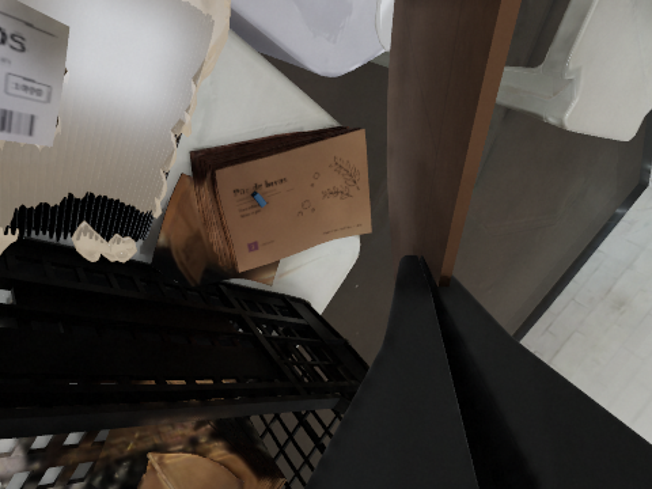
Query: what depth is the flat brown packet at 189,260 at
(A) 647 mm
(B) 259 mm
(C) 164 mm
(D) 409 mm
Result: (D) 409 mm
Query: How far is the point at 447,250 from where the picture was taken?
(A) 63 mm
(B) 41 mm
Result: (A) 63 mm
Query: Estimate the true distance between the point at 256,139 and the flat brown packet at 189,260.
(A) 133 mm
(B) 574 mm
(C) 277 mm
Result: (A) 133 mm
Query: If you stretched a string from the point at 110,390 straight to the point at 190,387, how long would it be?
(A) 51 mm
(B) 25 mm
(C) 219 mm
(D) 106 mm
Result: (A) 51 mm
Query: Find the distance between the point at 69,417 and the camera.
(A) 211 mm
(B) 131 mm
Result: (A) 211 mm
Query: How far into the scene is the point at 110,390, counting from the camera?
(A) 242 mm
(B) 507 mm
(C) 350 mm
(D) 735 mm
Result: (A) 242 mm
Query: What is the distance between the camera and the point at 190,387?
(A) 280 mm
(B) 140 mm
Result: (A) 280 mm
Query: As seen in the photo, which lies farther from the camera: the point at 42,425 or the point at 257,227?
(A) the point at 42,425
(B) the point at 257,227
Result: (B) the point at 257,227
